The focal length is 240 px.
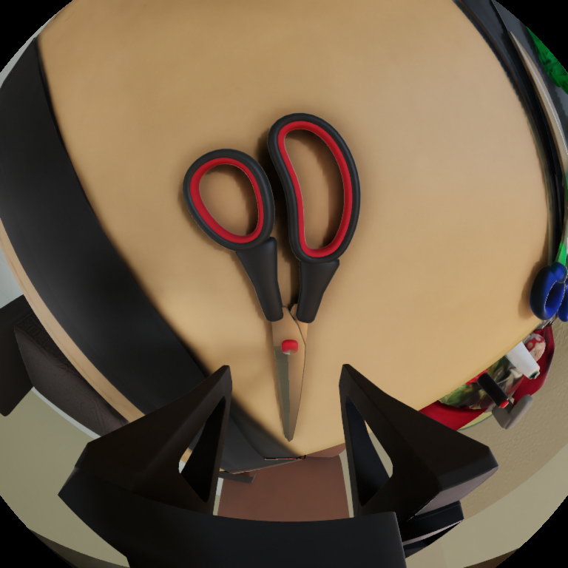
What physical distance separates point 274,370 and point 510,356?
645 millimetres

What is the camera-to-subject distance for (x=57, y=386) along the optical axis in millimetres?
1045

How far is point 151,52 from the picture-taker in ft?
0.260

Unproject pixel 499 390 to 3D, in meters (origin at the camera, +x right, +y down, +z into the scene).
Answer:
(0.497, 0.246, 0.367)

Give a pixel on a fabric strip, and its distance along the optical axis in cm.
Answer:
[54,232], 11.7 cm

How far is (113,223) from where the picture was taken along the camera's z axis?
11.9 centimetres

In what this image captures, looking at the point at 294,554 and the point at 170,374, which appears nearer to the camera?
the point at 294,554

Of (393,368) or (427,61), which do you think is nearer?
(427,61)

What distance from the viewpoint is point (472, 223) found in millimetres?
115

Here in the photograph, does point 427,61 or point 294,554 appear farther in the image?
point 427,61

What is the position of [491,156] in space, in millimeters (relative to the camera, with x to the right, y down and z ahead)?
(129, -80, 98)

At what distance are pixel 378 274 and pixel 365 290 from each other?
0.038 ft

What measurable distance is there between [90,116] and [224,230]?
0.122 m

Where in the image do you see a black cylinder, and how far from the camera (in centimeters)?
(484, 383), 41.0 centimeters

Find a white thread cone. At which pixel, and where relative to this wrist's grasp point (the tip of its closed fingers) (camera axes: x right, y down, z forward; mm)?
[527, 362], offset (585, 146, 245)

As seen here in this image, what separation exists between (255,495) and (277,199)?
976mm

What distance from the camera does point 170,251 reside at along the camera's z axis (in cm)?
12.6

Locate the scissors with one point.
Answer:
(325, 263)

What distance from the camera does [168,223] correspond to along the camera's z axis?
12.0cm

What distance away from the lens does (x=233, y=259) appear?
0.418ft

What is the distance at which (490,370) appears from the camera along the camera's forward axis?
0.464 metres
